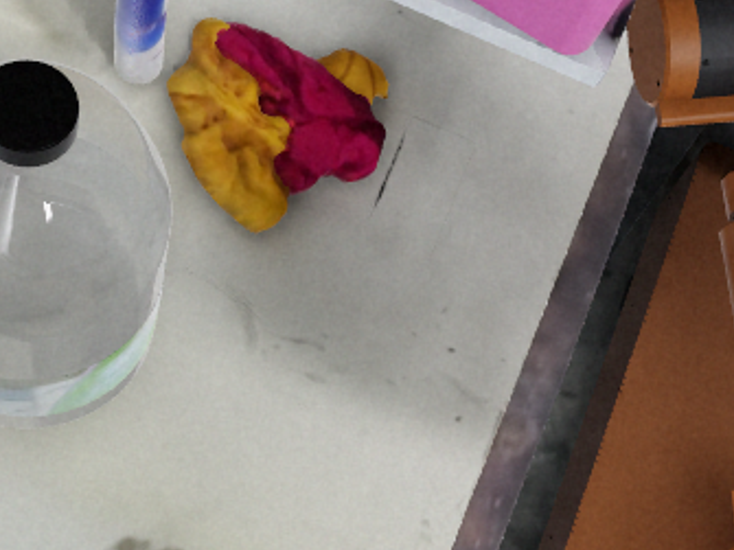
Which of the surface at (220, 130) and the surface at (647, 369) is the camera farther from? Answer in a sentence. Answer: Of the pair the surface at (220, 130) and the surface at (647, 369), the one farther out is the surface at (647, 369).
please estimate depth for the yellow cloth seen at (220, 108)
(Unit: cm) Answer in a sentence. Answer: The distance from the camera to the yellow cloth seen at (220, 108) comes out to 125 cm.
From the camera's point of view, is the surface at (31, 402) or the surface at (614, 371) farther away? Answer in a sentence. Answer: Of the surface at (614, 371) and the surface at (31, 402), the one sitting further away is the surface at (614, 371).
The surface at (202, 150) closer than the surface at (669, 130)? Answer: yep
Are the camera and the red cloth seen at (325, 119) less than 91 cm apart? Answer: nope
Is the separation between the surface at (246, 209) and the camera under 70 cm? Answer: nope
